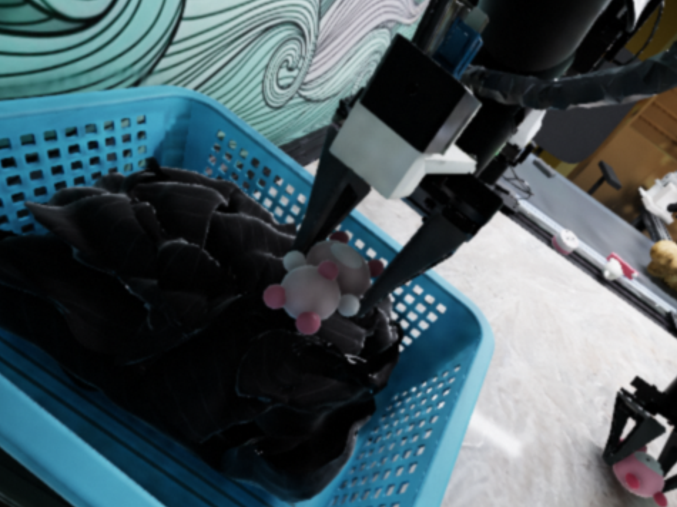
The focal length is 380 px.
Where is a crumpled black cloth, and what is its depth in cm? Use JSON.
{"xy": [153, 272], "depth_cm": 22.4}
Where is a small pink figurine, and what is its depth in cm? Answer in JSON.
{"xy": [650, 480], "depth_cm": 40.9}
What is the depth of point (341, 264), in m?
0.221
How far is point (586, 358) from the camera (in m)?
0.574
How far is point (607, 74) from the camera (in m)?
0.110
